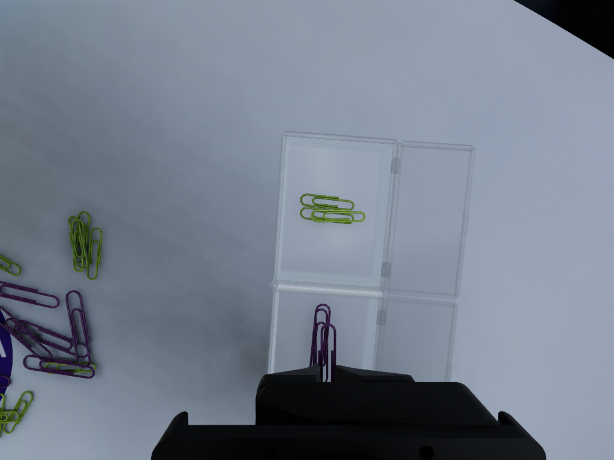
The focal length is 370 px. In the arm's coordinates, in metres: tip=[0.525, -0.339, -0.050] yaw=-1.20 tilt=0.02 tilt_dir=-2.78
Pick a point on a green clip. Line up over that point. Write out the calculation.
Green clip: pixel (326, 205)
Where the gripper would land: (324, 355)
Offset right in the image ≈ 0.000 m
Offset up in the image ≈ 0.092 m
Image right, in the arm's axes = (cos(yaw), sin(yaw)) = (cos(-1.20), sin(-1.20)) = (0.362, -0.932)
Image up, in the arm's axes = (-sin(yaw), cos(yaw)) = (0.932, 0.362)
Move = offset right × image right + offset up × image up = 0.000 × (0.362, -0.932) + 0.092 × (0.932, 0.362) = (0.086, 0.033) m
New position = tip + move = (0.525, -0.339) + (0.086, 0.033) = (0.611, -0.306) m
Length of the move = √(0.086² + 0.033²) = 0.092 m
Already lined up (within 0.02 m)? 0.092 ≥ 0.02, so no
